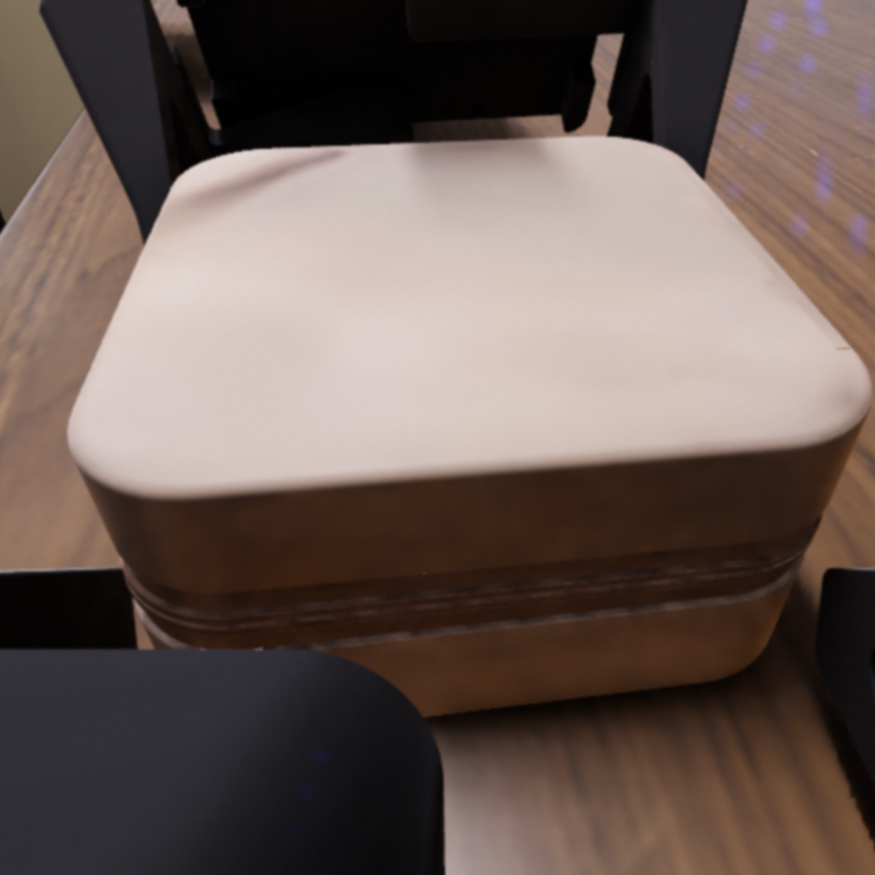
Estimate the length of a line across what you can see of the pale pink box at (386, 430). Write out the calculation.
Real span: about 8.9 cm
Edge pixels: (68, 443), (868, 412)
Span in the image = sqrt((868 - 68)^2 + (443 - 412)^2) = 801 px
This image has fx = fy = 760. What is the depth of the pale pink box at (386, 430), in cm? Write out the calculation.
Depth = focal length * real span / span in the image = 760 * 8.9 / 801 = 8.4 cm
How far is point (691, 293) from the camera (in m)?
0.106
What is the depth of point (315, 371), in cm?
9.2
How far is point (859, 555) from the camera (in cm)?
13.4
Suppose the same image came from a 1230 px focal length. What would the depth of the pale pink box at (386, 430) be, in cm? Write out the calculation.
Depth = focal length * real span / span in the image = 1230 * 8.9 / 801 = 13.7 cm
